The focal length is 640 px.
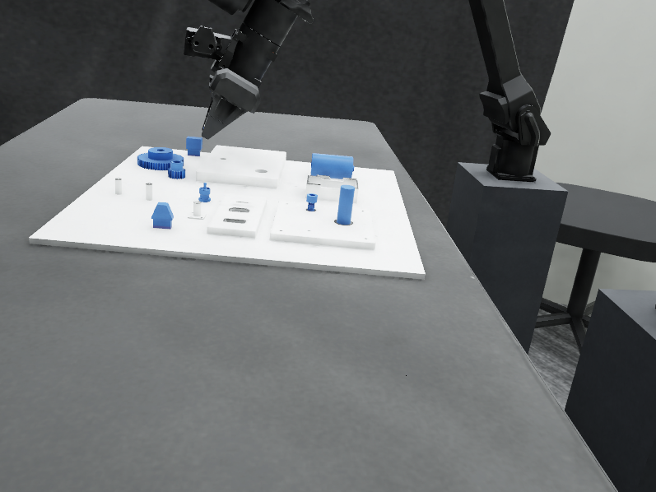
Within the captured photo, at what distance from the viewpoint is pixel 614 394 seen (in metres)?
0.62

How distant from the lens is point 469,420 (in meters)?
0.42

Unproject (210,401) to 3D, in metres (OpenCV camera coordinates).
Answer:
(-0.076, 0.101, 0.416)

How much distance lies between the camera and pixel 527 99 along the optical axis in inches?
38.25

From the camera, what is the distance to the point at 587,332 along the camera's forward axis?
26.41 inches

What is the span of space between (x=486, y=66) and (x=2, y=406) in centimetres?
82.8

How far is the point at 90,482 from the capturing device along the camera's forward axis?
0.34 metres

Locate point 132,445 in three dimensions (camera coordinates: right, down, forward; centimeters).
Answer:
(-11.3, 11.6, 37.1)

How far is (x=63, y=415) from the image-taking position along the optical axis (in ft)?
1.28

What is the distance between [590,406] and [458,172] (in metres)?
0.54

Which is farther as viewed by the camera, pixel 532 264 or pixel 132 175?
pixel 532 264

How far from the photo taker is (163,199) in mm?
756

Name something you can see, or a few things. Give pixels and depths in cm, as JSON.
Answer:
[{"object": "blue peg", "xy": [348, 190], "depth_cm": 69.4}, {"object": "large blue gear", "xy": [162, 161], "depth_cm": 86.9}]

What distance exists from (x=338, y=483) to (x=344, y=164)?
1.926 feet

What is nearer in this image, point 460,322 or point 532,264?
point 460,322

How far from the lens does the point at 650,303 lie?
632 mm

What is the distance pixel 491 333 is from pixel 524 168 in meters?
0.56

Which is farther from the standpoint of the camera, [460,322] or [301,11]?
[301,11]
